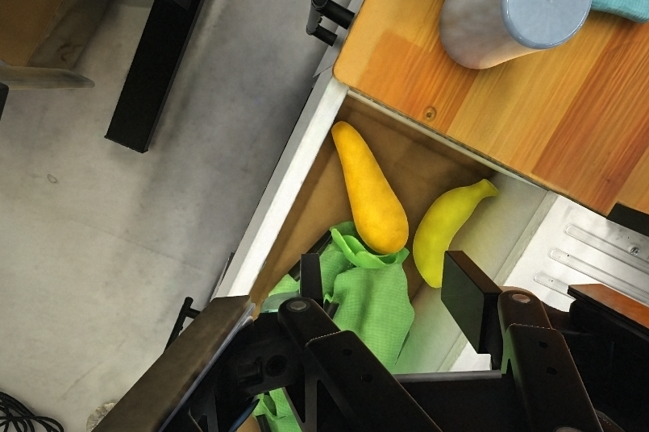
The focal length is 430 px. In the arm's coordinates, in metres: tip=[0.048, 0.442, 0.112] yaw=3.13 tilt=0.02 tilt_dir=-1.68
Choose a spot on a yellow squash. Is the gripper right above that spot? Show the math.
Yellow squash: pixel (381, 213)
Where the gripper would land: (337, 179)
Gap right in the image ≈ 0.028 m
Gap up in the image ≈ -0.019 m
Image right, in the arm's axes = (cos(yaw), sin(yaw)) = (cos(3.13), sin(3.13)) = (-1.000, 0.012)
Image up, in the arm's axes = (-sin(yaw), cos(yaw)) = (-0.012, -1.000)
Move = gap right · image right + gap up · image up = 0.028 · (-1.000, 0.012) + (-0.019) · (-0.012, -1.000) = (-0.028, 0.019) m
New position = tip + move = (0.048, 0.442) + (-0.028, 0.019) = (0.020, 0.461) m
Length of the move = √((-0.028)² + 0.019²) = 0.034 m
Lined up (within 0.02 m)? 0.034 ≥ 0.02, so no
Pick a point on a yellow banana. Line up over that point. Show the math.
Yellow banana: pixel (429, 234)
Where the gripper would land: (337, 179)
Gap right in the image ≈ 0.073 m
Gap up in the image ≈ -0.045 m
Image right, in the arm's axes = (cos(yaw), sin(yaw)) = (cos(3.13), sin(3.13)) = (-1.000, 0.012)
Image up, in the arm's axes = (-sin(yaw), cos(yaw)) = (-0.012, -1.000)
Move = gap right · image right + gap up · image up = 0.073 · (-1.000, 0.012) + (-0.045) · (-0.012, -1.000) = (-0.072, 0.046) m
New position = tip + move = (0.048, 0.442) + (-0.072, 0.046) = (-0.024, 0.488) m
Length of the move = √((-0.072)² + 0.046²) = 0.085 m
Lined up to begin with (within 0.02 m)? 0.085 ≥ 0.02, so no
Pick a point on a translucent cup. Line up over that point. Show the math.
Translucent cup: pixel (482, 37)
Where the gripper would land: (337, 179)
Gap right in the image ≈ 0.056 m
Gap up in the image ≈ 0.093 m
Image right, in the arm's axes = (cos(yaw), sin(yaw)) = (cos(3.13), sin(3.13)) = (-1.000, 0.012)
Image up, in the arm's axes = (-sin(yaw), cos(yaw)) = (-0.012, -1.000)
Move = gap right · image right + gap up · image up = 0.056 · (-1.000, 0.012) + 0.093 · (-0.012, -1.000) = (-0.057, -0.092) m
New position = tip + move = (0.048, 0.442) + (-0.057, -0.092) = (-0.009, 0.350) m
Length of the move = √((-0.057)² + (-0.092)²) = 0.108 m
Lined up to begin with (within 0.02 m)? 0.108 ≥ 0.02, so no
